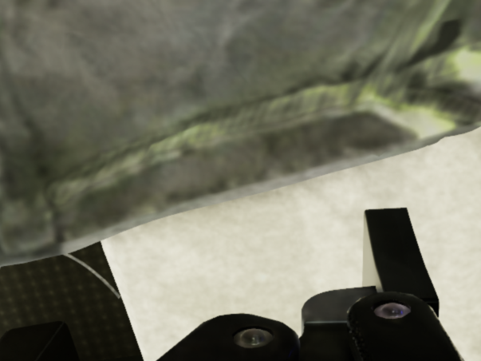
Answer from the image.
Input: Is the point at column 419, row 138 inside 20 cm of the manipulator's finger tips? Return a boolean.
Output: true
Input: Still short of the point at column 239, row 250 after the jaws advance 30 cm straight ahead? Return a boolean.
Output: false
Input: Question for the scene: gripper goes 24 cm ahead in its facing direction — is the point at column 22, row 103 still beyond it? Return a boolean.
Output: false
Input: Left of the end effector or right of it, where's the point at column 239, row 250?
Output: From what I can see, left.
